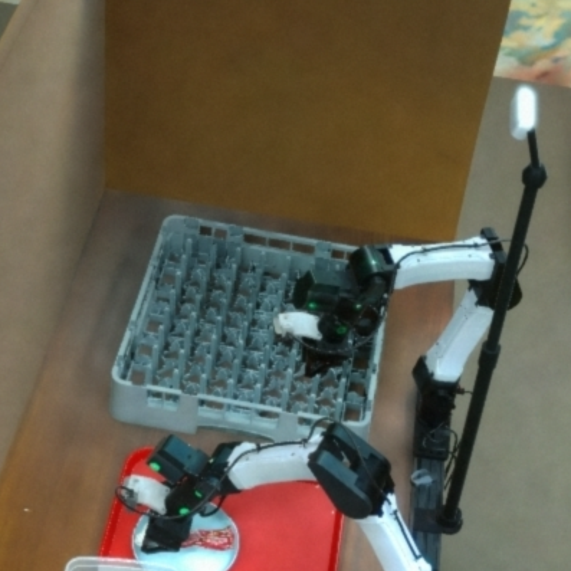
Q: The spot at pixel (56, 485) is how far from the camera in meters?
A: 2.40 m
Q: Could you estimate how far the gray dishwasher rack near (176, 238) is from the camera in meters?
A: 2.83 m
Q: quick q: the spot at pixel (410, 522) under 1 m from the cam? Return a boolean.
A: False
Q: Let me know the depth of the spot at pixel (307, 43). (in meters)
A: 2.68 m
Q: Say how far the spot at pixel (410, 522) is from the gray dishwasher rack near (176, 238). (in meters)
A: 0.83 m
